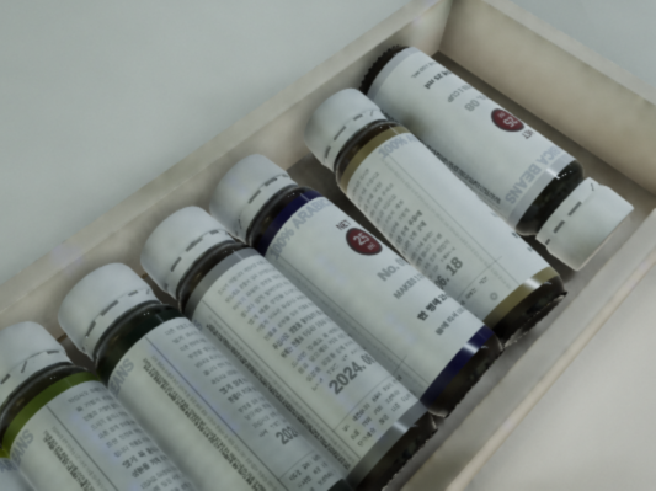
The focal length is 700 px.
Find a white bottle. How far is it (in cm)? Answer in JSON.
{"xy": [419, 222], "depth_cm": 17.2}
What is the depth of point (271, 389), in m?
0.153
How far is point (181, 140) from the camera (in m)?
0.214
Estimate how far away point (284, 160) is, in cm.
20.1
